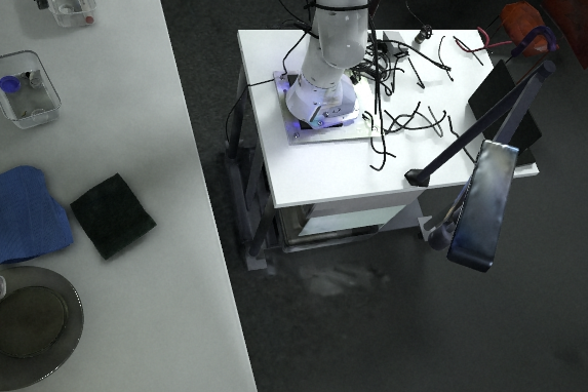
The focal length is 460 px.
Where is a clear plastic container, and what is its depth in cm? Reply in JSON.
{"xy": [47, 92], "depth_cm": 103.1}
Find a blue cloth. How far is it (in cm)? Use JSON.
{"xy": [28, 217], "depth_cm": 90.5}
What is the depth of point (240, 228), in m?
1.892
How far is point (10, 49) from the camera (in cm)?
105.3
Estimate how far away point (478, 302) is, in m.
2.118
